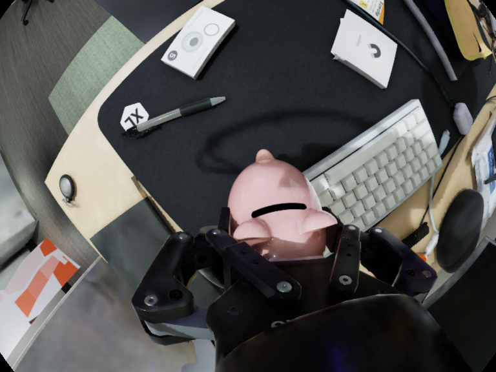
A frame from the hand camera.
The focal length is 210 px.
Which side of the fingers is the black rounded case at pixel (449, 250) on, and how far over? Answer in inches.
15.7 in to the right.
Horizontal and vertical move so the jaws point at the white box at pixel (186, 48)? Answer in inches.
3.6 in to the left / 6.6 in up.
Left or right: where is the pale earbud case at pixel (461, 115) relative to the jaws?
Right.
